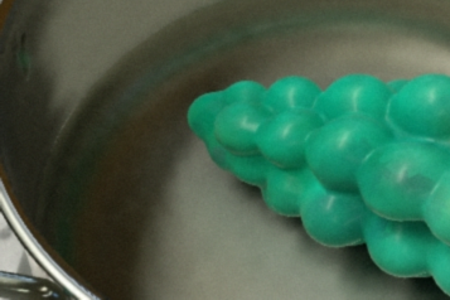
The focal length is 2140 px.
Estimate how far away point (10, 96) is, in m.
0.38
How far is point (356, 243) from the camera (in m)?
0.41
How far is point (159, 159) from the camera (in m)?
0.43
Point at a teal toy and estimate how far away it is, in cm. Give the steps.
Position in the image: (444, 174)
Edges: (367, 246), (437, 74)
Size in pixels = √((437 - 367)² + (246 - 74)²) = 186 px
Actual size ≈ 3.5 cm
Distance = focal length × actual size / size in pixels = 2140 × 3.5 / 186 = 40.3 cm
